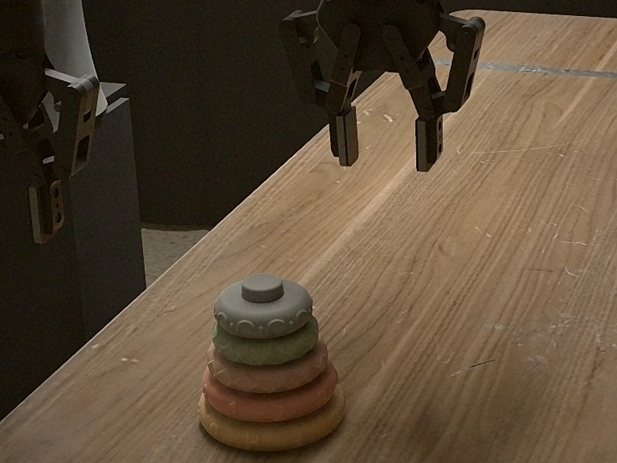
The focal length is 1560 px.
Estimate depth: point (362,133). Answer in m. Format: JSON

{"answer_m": 1.51}

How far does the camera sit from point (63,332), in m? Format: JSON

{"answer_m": 1.61}

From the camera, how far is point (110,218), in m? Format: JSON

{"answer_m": 1.63}

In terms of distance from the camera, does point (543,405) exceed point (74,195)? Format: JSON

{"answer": false}

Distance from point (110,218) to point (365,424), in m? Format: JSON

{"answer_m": 0.69}

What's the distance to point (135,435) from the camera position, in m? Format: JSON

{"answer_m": 1.00}

